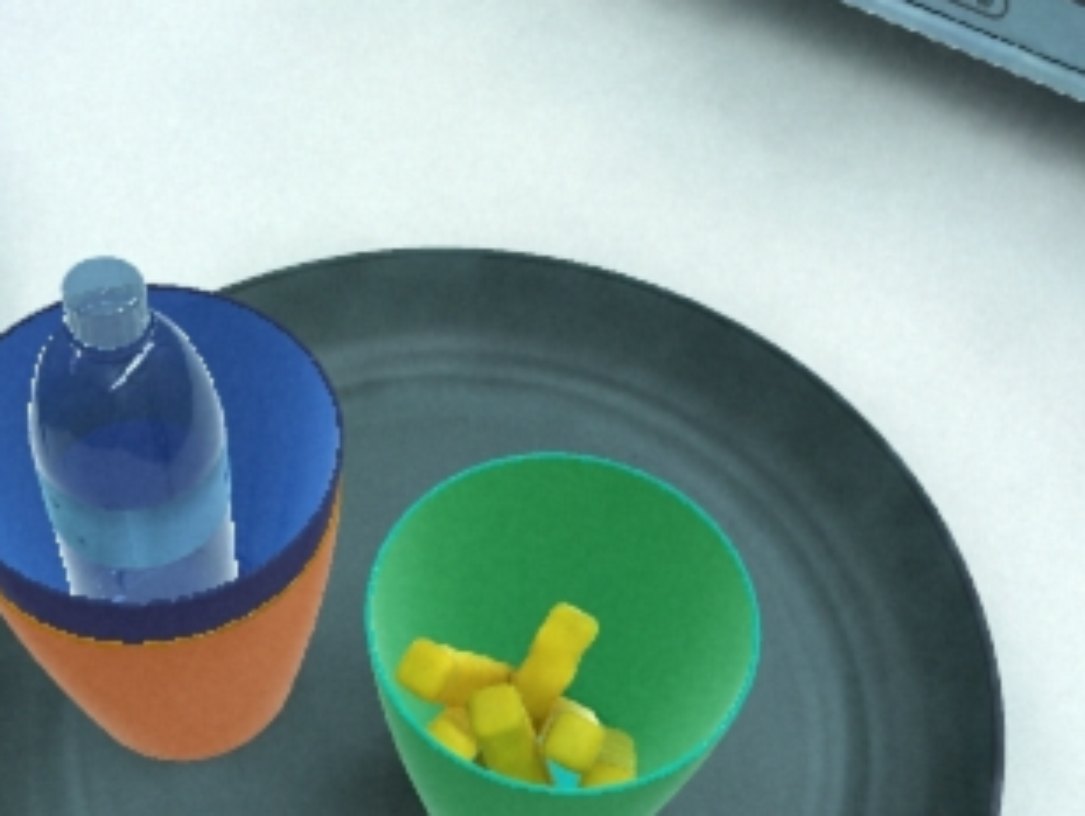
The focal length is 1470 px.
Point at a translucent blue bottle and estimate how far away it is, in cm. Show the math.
Location: (113, 495)
Edge pixels: (31, 448), (223, 409)
Size in pixels = √((223 − 31)² + (448 − 409)²) = 196 px
Actual size ≈ 3.7 cm
Distance = focal length × actual size / size in pixels = 1470 × 3.7 / 196 = 27.8 cm
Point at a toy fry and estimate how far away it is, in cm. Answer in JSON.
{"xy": [435, 674], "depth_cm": 30.7}
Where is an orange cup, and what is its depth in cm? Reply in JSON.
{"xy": [232, 702], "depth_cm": 31.7}
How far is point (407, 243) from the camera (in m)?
0.459
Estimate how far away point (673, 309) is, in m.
0.404
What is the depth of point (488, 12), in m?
0.523
